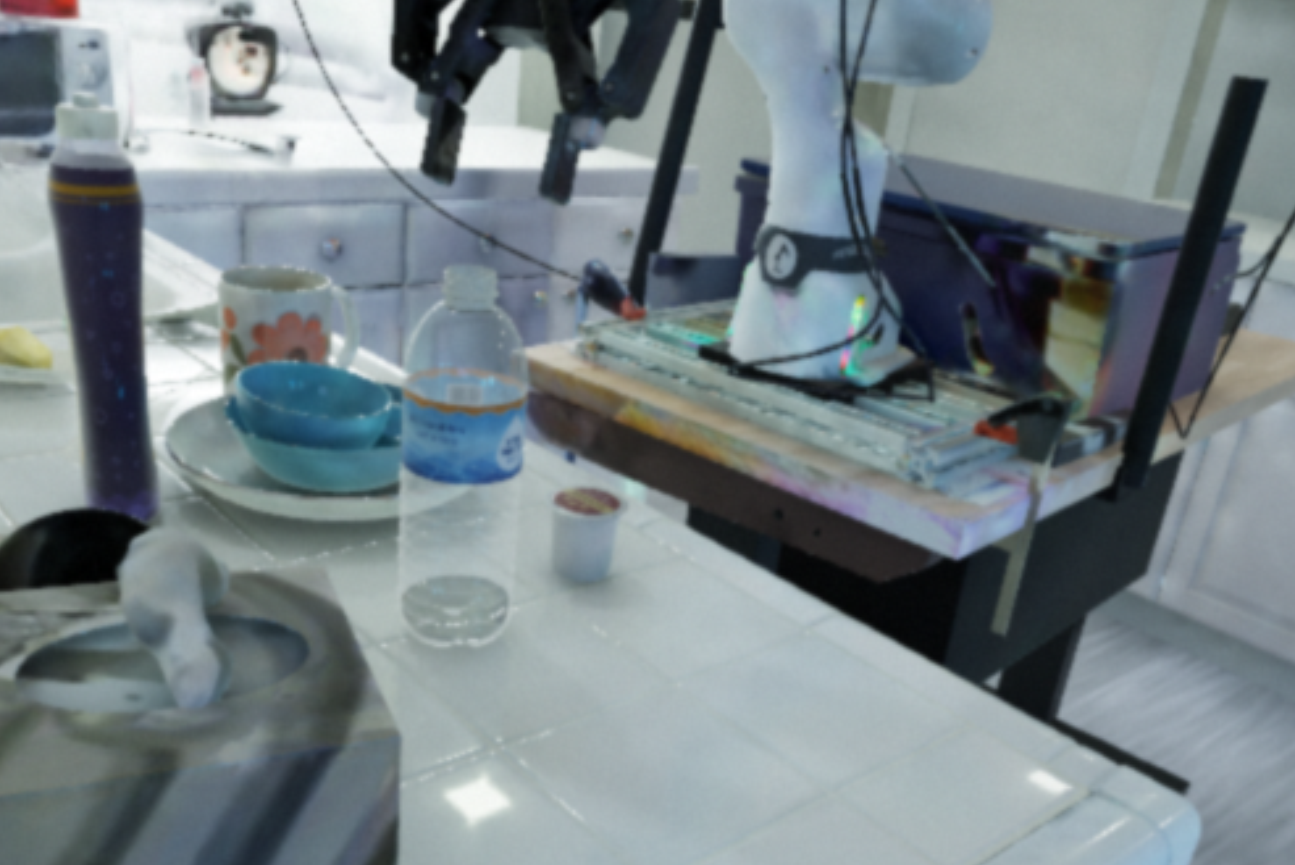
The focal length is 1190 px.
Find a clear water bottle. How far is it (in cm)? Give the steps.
Pixel: (450, 403)
Opposite edges: (459, 644), (468, 265)
Size in pixels = sqrt((468 - 459)^2 + (644 - 265)^2) = 379 px
Physical size ≈ 19.3 cm
Depth = focal length * physical size / size in pixels = 1190 * 19.3 / 379 = 60.6 cm
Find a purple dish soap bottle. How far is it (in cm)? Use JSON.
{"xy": [98, 216], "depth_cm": 64.0}
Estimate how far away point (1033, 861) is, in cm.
52.0
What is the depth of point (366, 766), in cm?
33.5
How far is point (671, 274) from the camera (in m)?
1.47
